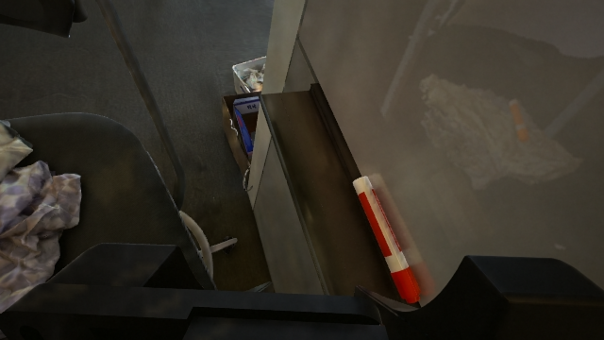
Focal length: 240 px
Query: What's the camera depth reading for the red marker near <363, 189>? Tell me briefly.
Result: The red marker near <363, 189> is at a depth of 239 mm.
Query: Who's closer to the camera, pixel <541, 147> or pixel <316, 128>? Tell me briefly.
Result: From the camera's viewpoint, the closer of pixel <541, 147> and pixel <316, 128> is pixel <541, 147>.
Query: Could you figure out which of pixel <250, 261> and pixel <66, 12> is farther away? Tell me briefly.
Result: Of pixel <250, 261> and pixel <66, 12>, the more remote from the camera is pixel <250, 261>.
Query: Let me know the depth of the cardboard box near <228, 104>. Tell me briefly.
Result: Measured from the camera, the cardboard box near <228, 104> is 1115 mm away.
